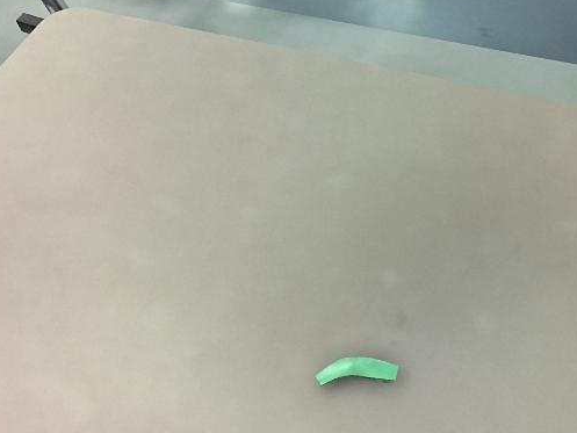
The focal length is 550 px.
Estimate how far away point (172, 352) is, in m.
0.266
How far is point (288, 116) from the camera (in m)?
0.339
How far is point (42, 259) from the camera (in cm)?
29.6
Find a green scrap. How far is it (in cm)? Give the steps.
Pixel: (341, 366)
Edges: (319, 373), (398, 366)
Span in pixels = √((398 − 319)² + (373 − 366)²) = 79 px
True span ≈ 3.6 cm
Depth = focal length × true span / span in pixels = 550 × 3.6 / 79 = 25.1 cm
